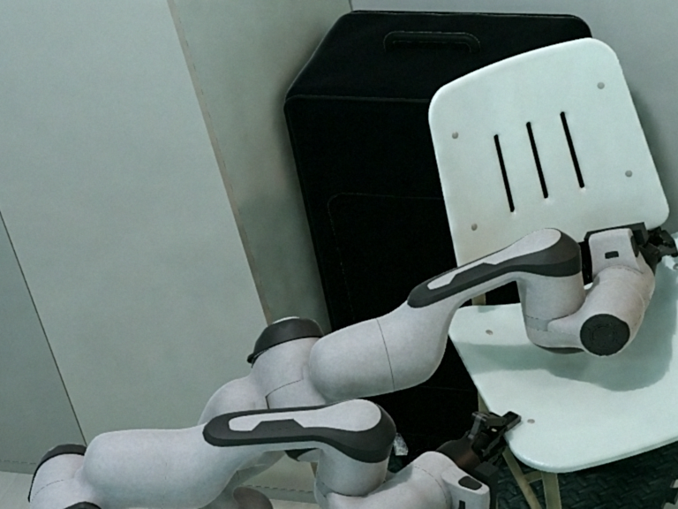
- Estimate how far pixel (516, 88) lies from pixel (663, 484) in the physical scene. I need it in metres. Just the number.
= 0.84
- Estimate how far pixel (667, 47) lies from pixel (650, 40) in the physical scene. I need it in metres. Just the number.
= 0.03
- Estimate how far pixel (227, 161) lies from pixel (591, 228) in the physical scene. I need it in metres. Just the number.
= 0.60
